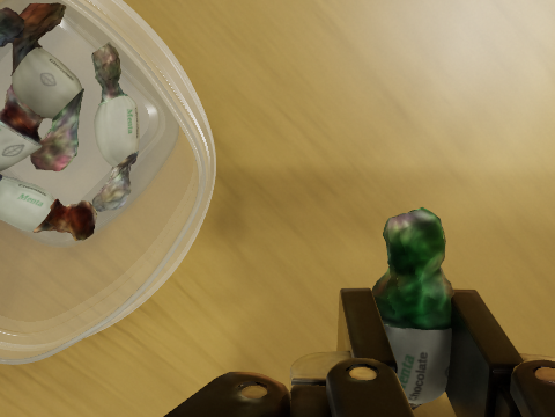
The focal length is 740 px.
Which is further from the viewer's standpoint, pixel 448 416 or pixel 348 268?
pixel 448 416

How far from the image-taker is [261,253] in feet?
1.006

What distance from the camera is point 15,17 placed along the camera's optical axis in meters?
0.257

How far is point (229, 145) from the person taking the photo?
0.291m

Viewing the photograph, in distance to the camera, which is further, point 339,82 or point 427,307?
point 339,82

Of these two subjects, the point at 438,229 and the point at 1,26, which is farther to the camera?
the point at 1,26

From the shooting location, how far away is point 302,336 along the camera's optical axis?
0.320m

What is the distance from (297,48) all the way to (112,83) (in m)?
0.070

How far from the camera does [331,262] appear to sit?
30.9 centimetres

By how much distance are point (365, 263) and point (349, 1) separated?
105 mm

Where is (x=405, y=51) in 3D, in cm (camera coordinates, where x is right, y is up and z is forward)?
(4.8, 5.9, 28.1)

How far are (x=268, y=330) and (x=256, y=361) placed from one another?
16 mm

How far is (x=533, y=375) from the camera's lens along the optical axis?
12.3cm

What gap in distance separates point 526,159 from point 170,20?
149 millimetres

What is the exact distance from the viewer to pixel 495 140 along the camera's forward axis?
29.3 cm

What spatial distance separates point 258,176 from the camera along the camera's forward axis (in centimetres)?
29.6

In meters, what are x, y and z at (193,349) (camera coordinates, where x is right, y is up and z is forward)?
(-0.036, -0.061, 0.321)
